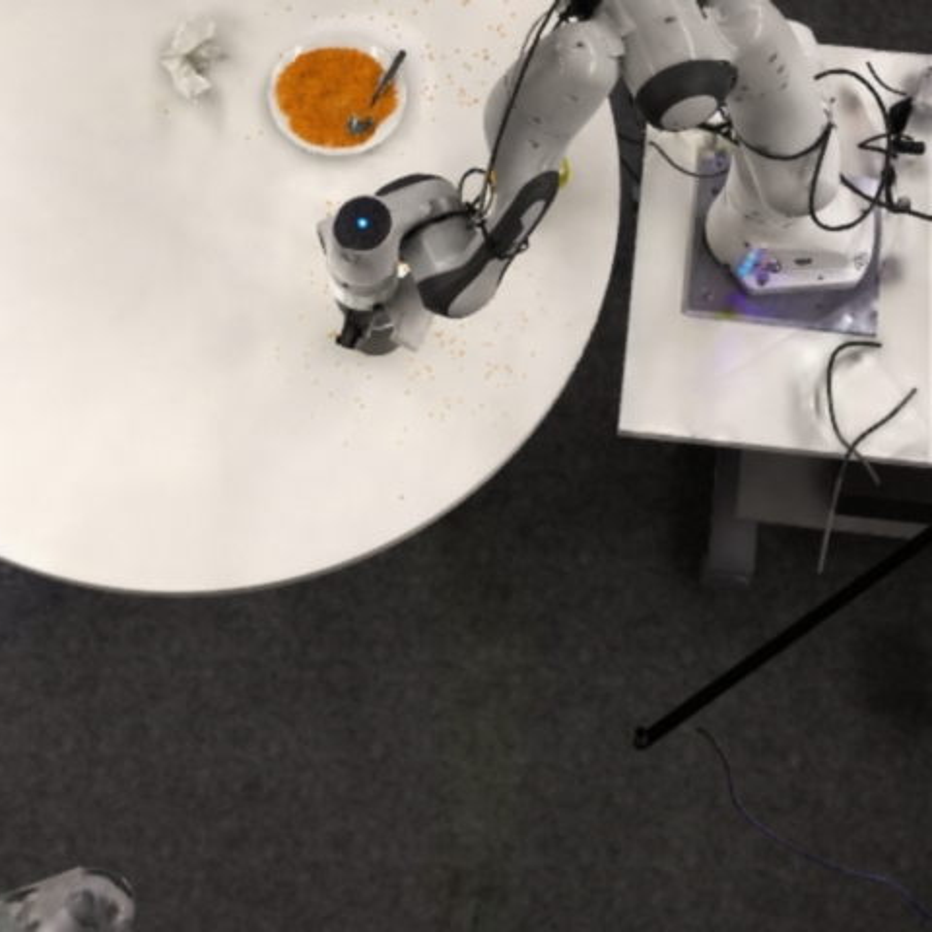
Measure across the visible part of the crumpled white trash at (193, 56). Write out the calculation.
Physical size ≈ 9.9 cm
Endpoints: (174, 84), (215, 25)
Size in pixels = √((215 - 174)² + (84 - 25)²) = 72 px
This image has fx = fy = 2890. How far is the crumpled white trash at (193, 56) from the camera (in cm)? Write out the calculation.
Distance = focal length · physical size / size in pixels = 2890 · 9.9 / 72 = 397.4 cm
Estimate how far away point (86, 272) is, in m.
3.98
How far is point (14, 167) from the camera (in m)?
4.03
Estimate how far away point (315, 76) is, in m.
4.05
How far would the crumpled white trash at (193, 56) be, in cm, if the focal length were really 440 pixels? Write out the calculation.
Distance = focal length · physical size / size in pixels = 440 · 9.9 / 72 = 60.5 cm
